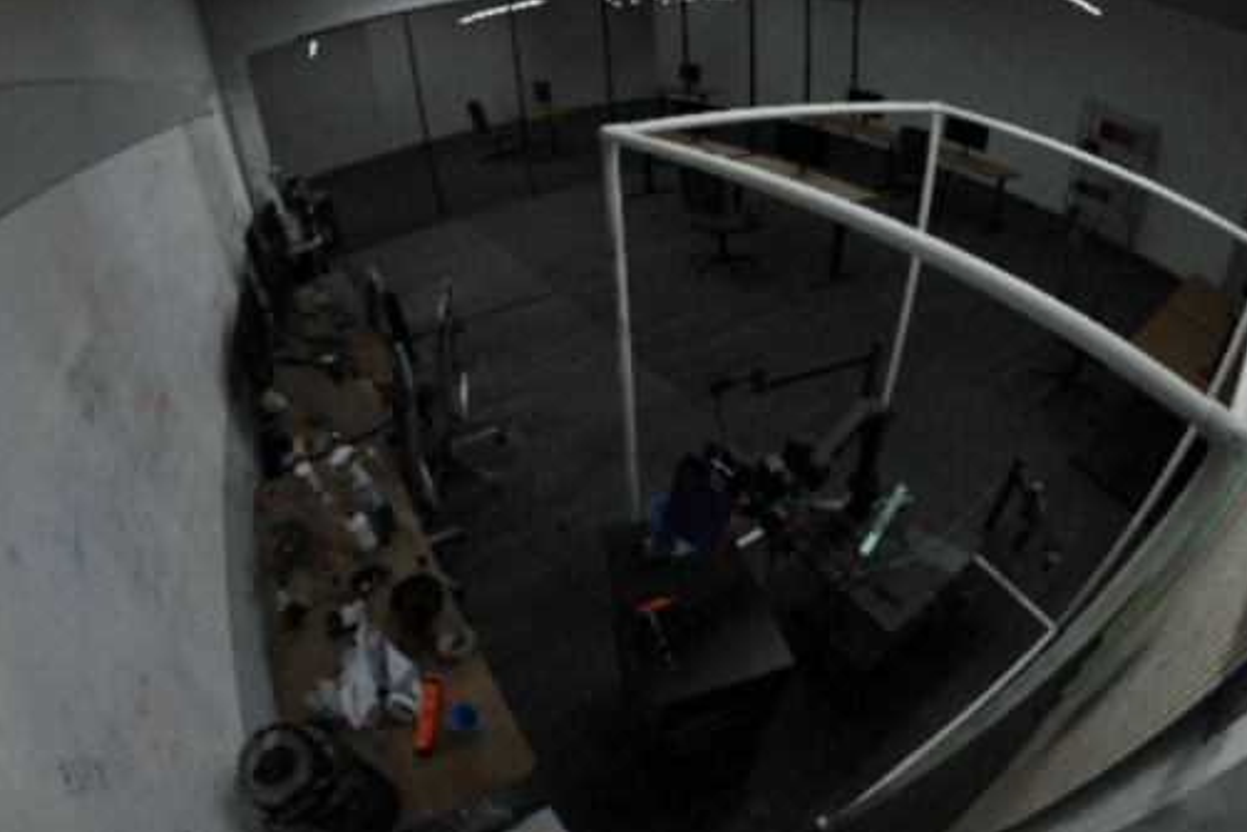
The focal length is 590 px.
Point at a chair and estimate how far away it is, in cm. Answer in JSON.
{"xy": [445, 376], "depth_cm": 258.7}
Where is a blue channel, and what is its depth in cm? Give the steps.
Pixel: (686, 520)
Edge pixels: (673, 481), (737, 513)
Span in pixels = sqrt((737 - 673)^2 + (513 - 481)^2) = 72 px
Actual span: about 12.6 cm
Distance = focal length * actual span / span in pixels = 590 * 12.6 / 72 = 103.2 cm
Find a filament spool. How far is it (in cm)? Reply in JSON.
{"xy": [249, 781], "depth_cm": 84.5}
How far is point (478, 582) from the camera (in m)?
2.568
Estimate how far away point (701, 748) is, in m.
1.429
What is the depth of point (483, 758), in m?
1.277
